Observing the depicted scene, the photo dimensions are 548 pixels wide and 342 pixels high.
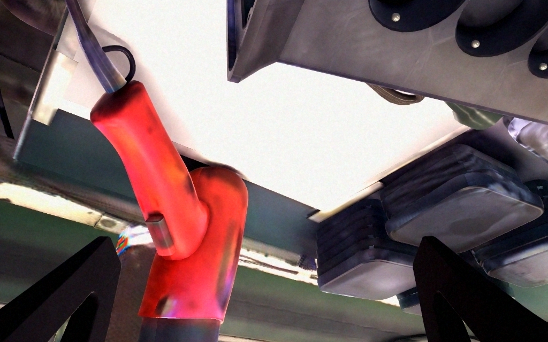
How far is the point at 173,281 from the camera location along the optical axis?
0.301 meters

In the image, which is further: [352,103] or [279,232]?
[279,232]

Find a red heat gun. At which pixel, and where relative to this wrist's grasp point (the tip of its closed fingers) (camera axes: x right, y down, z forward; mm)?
(210,206), offset (-58, 10, 240)

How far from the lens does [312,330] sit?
36.65 inches

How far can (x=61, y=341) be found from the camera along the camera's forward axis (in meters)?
0.093

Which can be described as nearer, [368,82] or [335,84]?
[368,82]

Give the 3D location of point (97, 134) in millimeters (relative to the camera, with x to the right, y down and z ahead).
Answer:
(-166, -34, 345)

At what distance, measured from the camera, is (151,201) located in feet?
0.959

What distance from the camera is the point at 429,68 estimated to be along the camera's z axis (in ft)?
0.550

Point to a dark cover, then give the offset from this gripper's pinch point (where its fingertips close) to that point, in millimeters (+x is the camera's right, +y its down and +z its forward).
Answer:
(456, 203), offset (170, 7, 229)

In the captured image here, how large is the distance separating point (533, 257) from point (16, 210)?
1.964 ft

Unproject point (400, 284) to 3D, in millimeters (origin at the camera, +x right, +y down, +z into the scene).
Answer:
(161, 144, 467)

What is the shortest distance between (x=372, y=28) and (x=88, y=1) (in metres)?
0.190

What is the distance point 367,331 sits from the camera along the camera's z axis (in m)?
0.958

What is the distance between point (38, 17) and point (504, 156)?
786mm

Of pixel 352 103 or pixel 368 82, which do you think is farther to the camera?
pixel 352 103

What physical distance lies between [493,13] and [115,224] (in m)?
0.429

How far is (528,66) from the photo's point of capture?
17.1cm

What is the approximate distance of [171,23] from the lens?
252 millimetres
